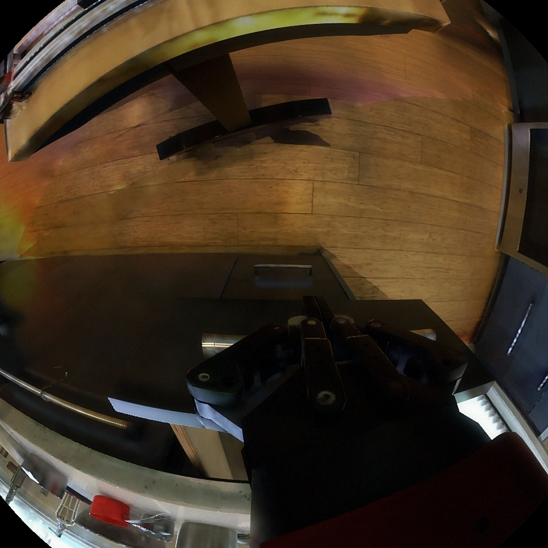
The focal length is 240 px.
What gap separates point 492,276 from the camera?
105.9cm

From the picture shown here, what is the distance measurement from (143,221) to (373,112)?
3.555 ft

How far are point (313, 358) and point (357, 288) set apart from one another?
1.053 m

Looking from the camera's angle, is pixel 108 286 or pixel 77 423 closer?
pixel 77 423

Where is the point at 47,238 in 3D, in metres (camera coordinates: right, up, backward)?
(-1.295, 0.215, -0.936)

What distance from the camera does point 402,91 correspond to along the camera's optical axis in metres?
0.721

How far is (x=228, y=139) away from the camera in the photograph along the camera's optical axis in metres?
0.823

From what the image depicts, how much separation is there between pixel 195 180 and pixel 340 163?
58.3cm

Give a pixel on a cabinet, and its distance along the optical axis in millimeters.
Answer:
(40, 309), 446 millimeters

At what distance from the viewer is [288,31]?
181 mm

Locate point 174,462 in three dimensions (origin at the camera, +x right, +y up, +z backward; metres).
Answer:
(-0.121, -0.228, -0.210)

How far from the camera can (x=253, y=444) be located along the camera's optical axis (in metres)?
0.058

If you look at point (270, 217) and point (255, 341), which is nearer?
point (255, 341)

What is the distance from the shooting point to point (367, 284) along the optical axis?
1064 mm

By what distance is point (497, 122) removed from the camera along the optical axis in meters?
0.710

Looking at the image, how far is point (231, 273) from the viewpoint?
74.2 centimetres

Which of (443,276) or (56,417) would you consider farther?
(443,276)

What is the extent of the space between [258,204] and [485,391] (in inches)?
35.88
